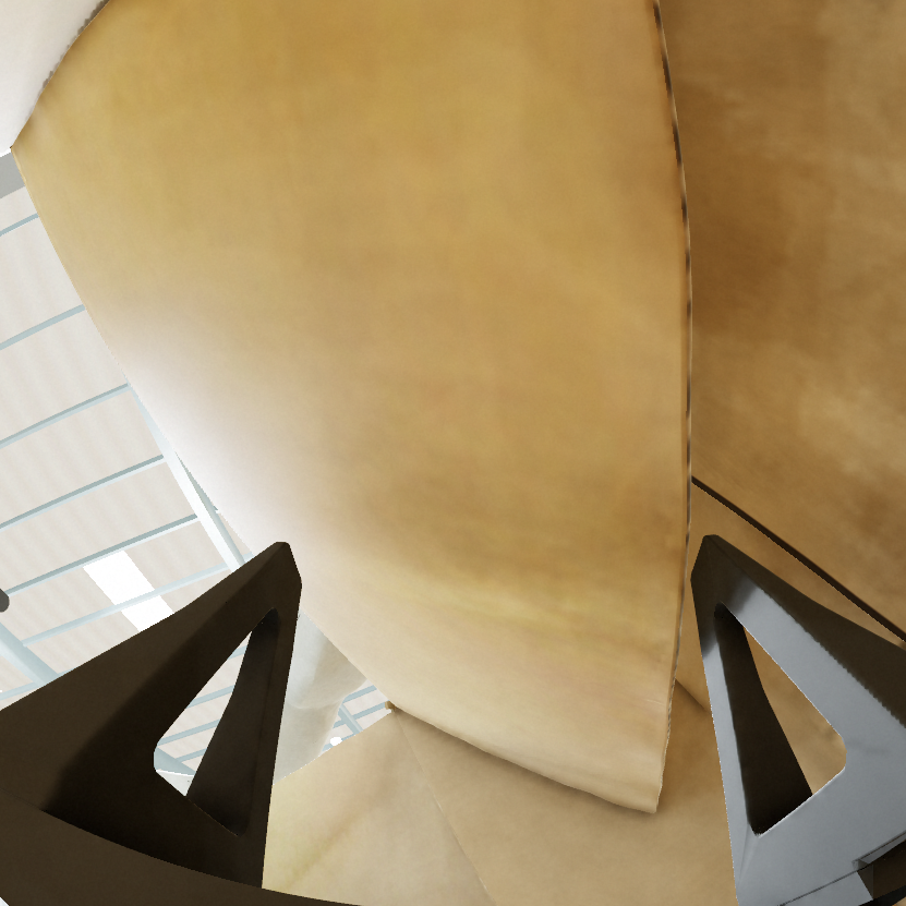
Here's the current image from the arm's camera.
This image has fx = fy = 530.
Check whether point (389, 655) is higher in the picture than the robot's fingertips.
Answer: No.
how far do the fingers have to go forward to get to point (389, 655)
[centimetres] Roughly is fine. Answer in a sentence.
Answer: Looking down the gripper's axis, the fingertips are behind point (389, 655) by 5 cm.
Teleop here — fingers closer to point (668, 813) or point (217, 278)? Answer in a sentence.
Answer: For point (668, 813) versus point (217, 278), the item nearer the tool tip is point (217, 278).
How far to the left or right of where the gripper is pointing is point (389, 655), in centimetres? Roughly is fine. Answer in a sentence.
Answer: The lateral offset of point (389, 655) from the gripper fingertips is 5 cm to the left.
